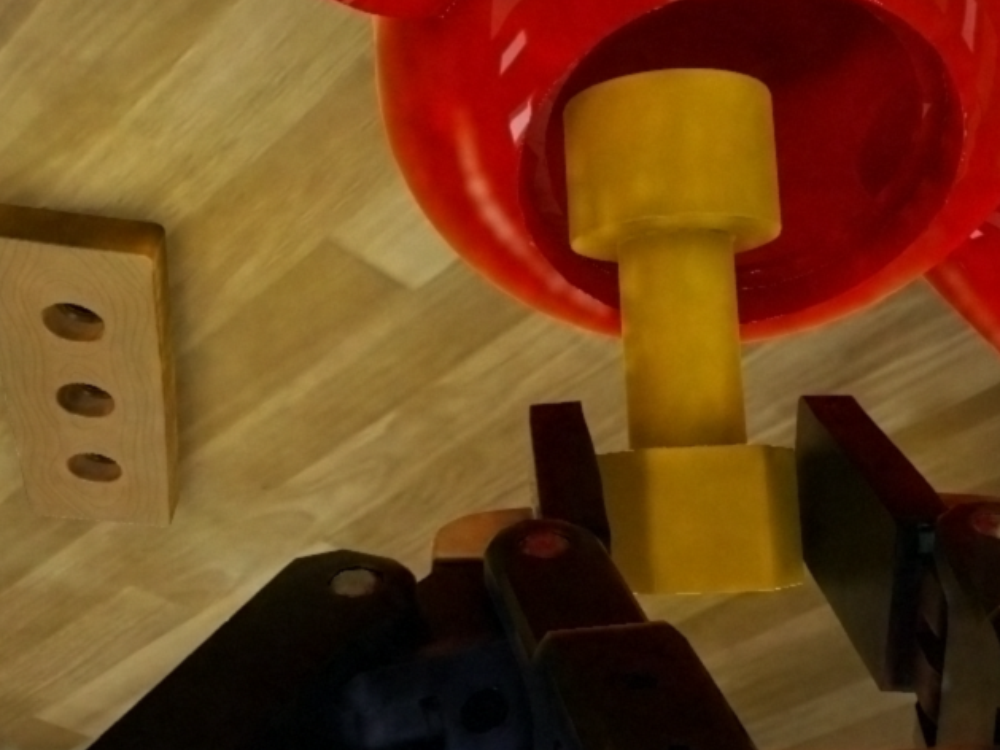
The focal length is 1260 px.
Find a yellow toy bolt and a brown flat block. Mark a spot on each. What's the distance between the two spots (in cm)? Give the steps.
Yellow toy bolt: pixel (681, 220), depth ≈ 15.9 cm
Brown flat block: pixel (124, 337), depth ≈ 30.5 cm
Gap across the image ≈ 11.3 cm
Depth gap = 30.5 - 15.9 = 14.6 cm
Distance = sqrt(gap across the image^2 + depth gap^2) = sqrt(11.3^2 + 14.6^2) = 18.5 cm
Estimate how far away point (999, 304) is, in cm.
20.4
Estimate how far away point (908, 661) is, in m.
0.134
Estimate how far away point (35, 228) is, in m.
0.284
